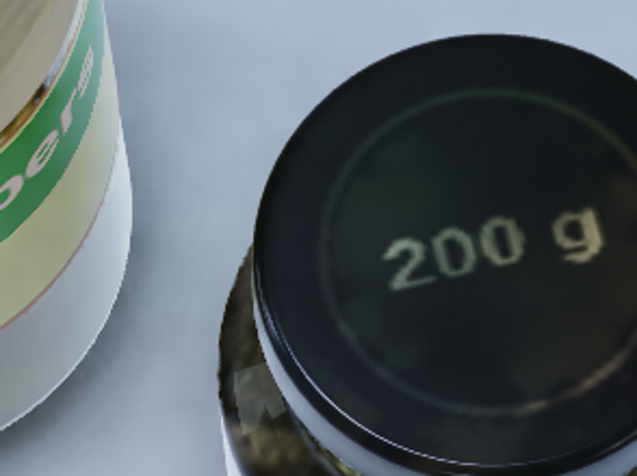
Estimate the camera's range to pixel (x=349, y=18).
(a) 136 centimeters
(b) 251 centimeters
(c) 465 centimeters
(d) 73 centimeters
(d) 73 centimeters
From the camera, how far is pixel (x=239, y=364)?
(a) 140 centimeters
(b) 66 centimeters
(b) 66 centimeters
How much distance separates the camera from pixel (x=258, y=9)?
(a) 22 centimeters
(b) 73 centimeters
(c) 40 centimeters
(b) 73 centimeters
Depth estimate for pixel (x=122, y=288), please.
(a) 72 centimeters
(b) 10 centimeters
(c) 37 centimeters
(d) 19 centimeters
(a) 72 centimeters
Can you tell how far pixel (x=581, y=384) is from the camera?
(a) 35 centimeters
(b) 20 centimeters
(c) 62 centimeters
(c) 62 centimeters
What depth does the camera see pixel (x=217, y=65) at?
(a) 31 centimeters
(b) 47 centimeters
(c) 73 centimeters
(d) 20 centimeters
(c) 73 centimeters
